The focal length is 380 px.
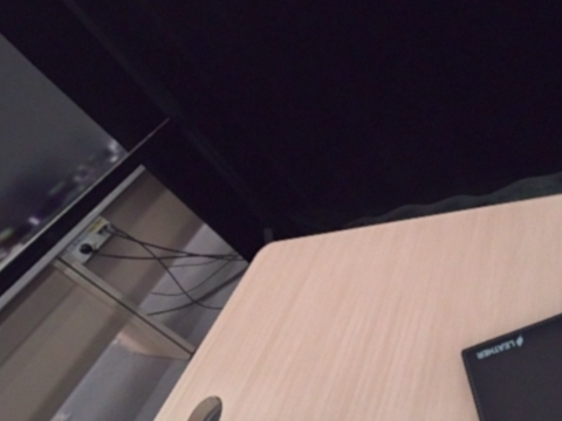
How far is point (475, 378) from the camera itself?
22.9 centimetres

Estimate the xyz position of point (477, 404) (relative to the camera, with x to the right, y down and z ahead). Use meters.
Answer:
(0.122, 0.120, 0.218)

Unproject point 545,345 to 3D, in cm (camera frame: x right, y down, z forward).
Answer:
(16.3, 8.4, 21.3)

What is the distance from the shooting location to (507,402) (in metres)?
0.206

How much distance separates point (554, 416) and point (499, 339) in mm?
56

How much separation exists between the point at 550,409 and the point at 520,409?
0.052ft

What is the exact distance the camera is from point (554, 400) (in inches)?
7.49

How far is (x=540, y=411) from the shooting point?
0.191m

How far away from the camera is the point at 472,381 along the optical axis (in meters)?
0.230

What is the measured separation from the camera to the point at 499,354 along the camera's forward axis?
228 millimetres

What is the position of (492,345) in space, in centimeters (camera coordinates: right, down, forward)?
(14.2, 9.1, 23.6)

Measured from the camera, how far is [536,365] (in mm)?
208

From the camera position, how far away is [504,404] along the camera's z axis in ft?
0.678

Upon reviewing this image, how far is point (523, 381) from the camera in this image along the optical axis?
0.207m
